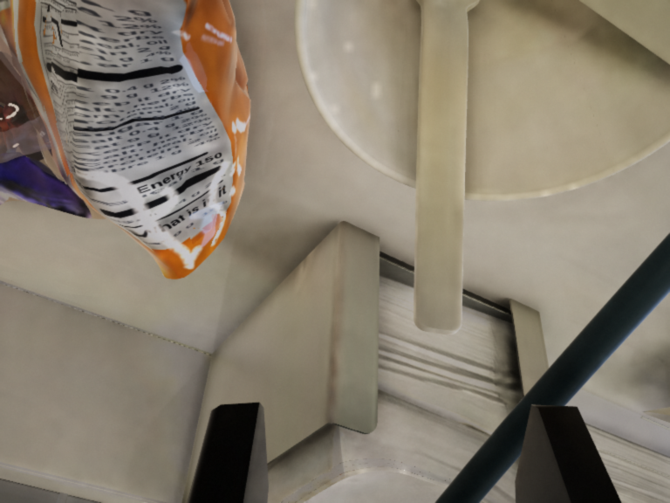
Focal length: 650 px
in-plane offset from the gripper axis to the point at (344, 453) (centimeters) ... left 0.4, down 12.5
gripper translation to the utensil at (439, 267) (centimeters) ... right 1.4, up 0.5, forward 4.5
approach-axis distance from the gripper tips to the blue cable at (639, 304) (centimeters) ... 4.4
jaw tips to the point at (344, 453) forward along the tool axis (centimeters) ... 11.3
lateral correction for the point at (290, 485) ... left
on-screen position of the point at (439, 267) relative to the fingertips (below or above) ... above
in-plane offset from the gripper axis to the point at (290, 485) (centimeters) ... left 2.8, down 15.8
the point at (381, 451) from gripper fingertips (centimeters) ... 18.2
